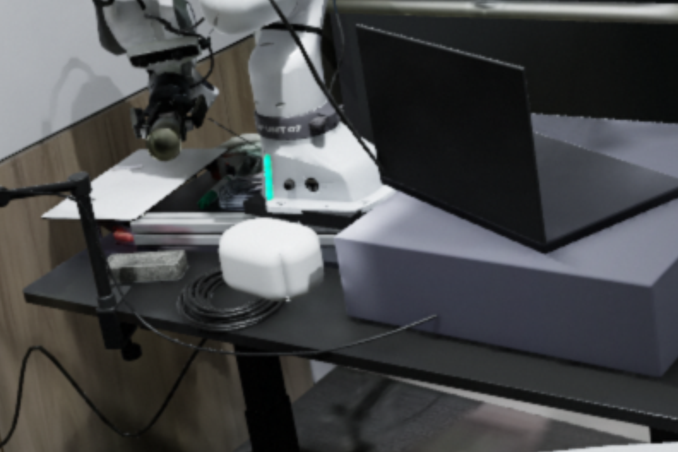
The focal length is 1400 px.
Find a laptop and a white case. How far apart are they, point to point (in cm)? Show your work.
Laptop: pixel (423, 103), depth ≈ 183.2 cm
White case: pixel (254, 254), depth ≈ 192.7 cm
Difference in the image plane ≈ 29.9 cm
Depth difference = 192.7 − 183.2 = 9.5 cm
Distance = √(difference in the image plane² + depth difference²) = √(29.9² + 9.5²) = 31.4 cm
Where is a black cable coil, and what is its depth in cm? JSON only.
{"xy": [252, 317], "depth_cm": 194.4}
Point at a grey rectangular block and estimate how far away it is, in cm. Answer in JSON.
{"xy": [156, 261], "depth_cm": 213.8}
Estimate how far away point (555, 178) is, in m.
1.862
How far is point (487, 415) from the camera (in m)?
3.165
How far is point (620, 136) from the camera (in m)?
1.997
